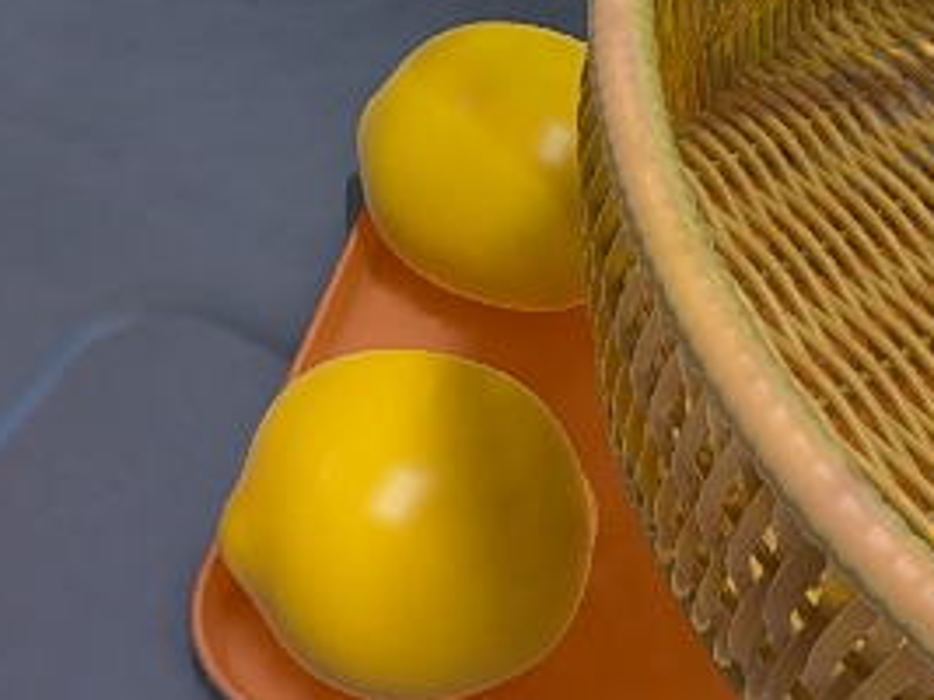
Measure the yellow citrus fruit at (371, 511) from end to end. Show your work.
Real size ≈ 7.7 cm
Edge pixels: (245, 461), (583, 596)
Apparent size = √((583 − 245)² + (596 − 461)²) = 364 px
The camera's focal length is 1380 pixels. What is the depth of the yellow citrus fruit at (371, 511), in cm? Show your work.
Depth = focal length × real size / apparent size = 1380 × 7.7 / 364 = 29.2 cm
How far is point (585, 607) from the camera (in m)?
0.344
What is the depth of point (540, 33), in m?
0.364
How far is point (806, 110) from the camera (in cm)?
27.4
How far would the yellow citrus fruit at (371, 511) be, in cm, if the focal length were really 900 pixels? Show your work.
Depth = focal length × real size / apparent size = 900 × 7.7 / 364 = 19.0 cm
